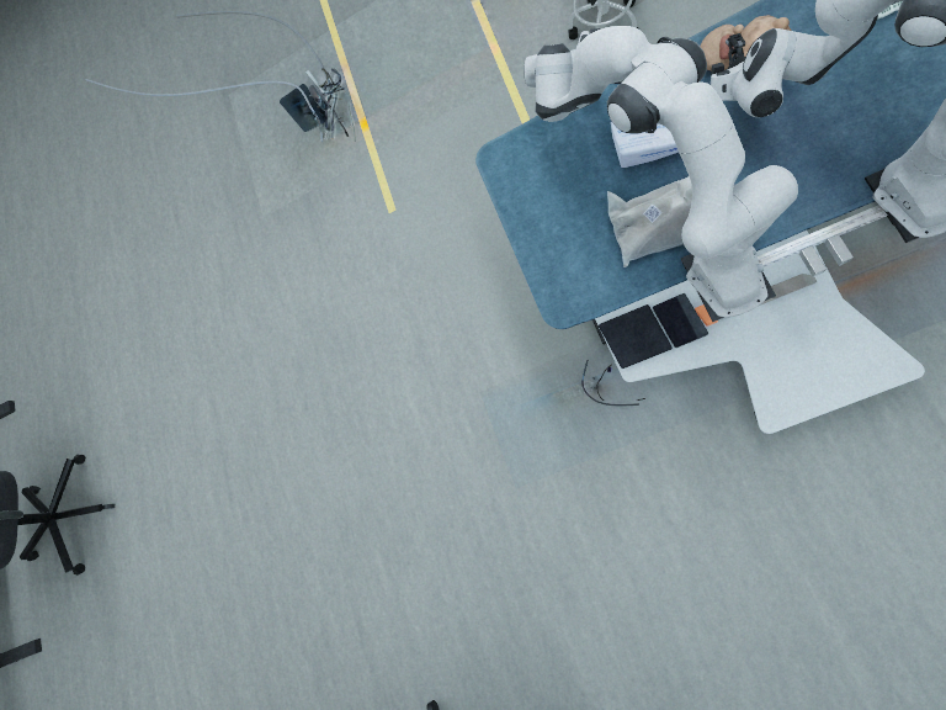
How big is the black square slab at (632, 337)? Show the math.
Physical size ≈ 20.1 cm
Endpoints: (609, 347), (659, 326)
Size in the image = √((659 − 609)² + (347 − 326)²) = 54 px
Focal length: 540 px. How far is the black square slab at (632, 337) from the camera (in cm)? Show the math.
Depth = focal length × physical size / size in the image = 540 × 20.1 / 54 = 201.0 cm
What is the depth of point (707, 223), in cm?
116.0
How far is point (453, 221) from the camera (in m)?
2.641
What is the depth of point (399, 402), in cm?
255.3
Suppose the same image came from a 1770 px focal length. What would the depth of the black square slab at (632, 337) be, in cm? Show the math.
Depth = focal length × physical size / size in the image = 1770 × 20.1 / 54 = 658.8 cm
